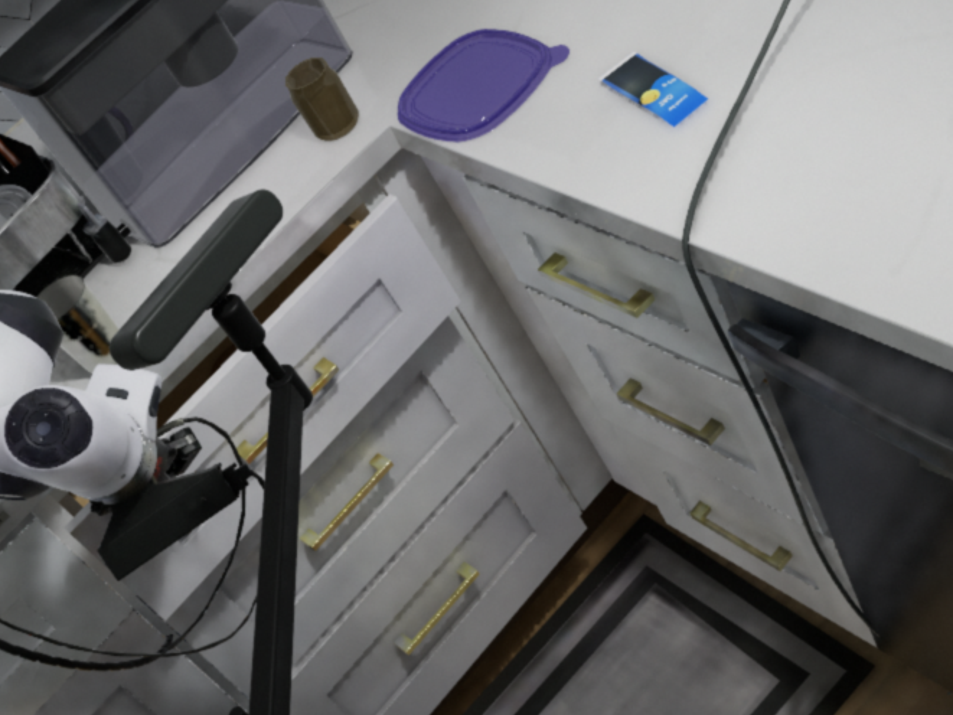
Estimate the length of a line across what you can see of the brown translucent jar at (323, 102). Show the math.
Physical size ≈ 10.0 cm
Endpoints: (300, 62), (343, 136)
Apparent size = √((343 − 300)² + (136 − 62)²) = 86 px
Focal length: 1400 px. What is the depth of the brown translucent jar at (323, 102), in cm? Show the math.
Depth = focal length × physical size / apparent size = 1400 × 10.0 / 86 = 162.8 cm
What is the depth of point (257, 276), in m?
1.577
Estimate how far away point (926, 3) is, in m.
1.385
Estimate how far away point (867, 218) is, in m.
1.231
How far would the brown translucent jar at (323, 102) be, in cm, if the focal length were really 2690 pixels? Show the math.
Depth = focal length × physical size / apparent size = 2690 × 10.0 / 86 = 312.8 cm
